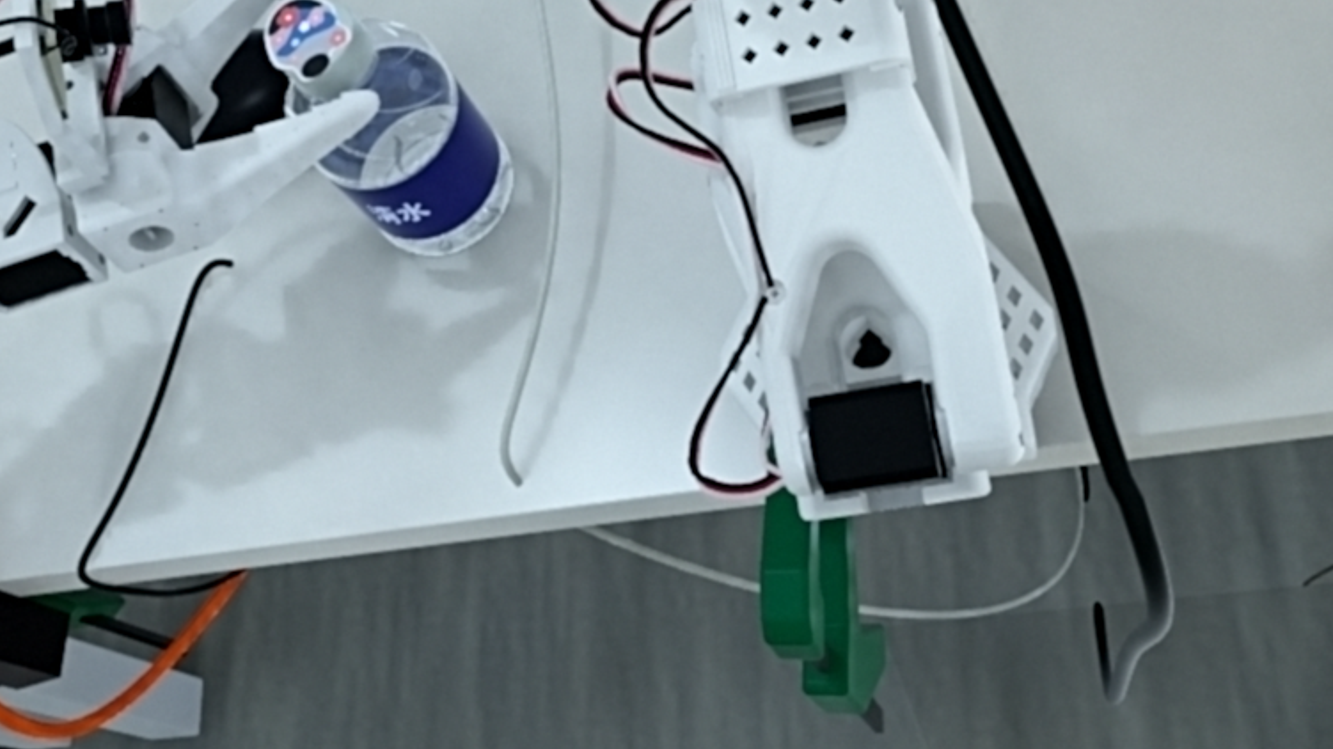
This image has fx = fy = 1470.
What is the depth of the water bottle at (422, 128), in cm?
52.7
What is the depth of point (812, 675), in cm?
50.4
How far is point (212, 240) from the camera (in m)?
0.486
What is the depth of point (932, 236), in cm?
36.5
